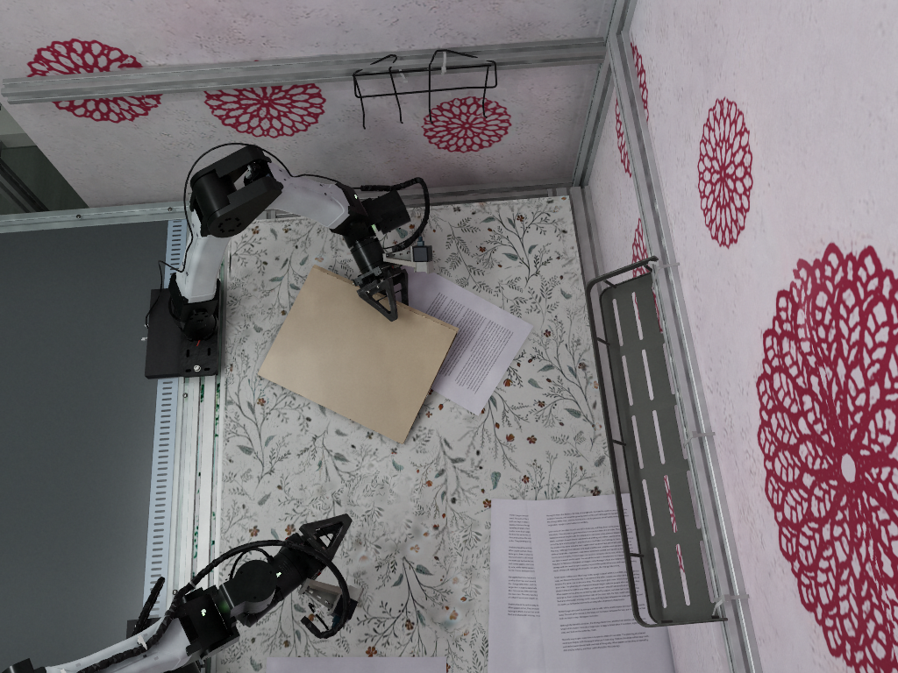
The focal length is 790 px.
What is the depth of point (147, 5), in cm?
118.2
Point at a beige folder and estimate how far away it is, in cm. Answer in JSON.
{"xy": [398, 362], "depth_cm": 146.6}
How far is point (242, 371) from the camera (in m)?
1.50
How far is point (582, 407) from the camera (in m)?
1.46
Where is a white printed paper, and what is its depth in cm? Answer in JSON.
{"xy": [521, 646], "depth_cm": 130.3}
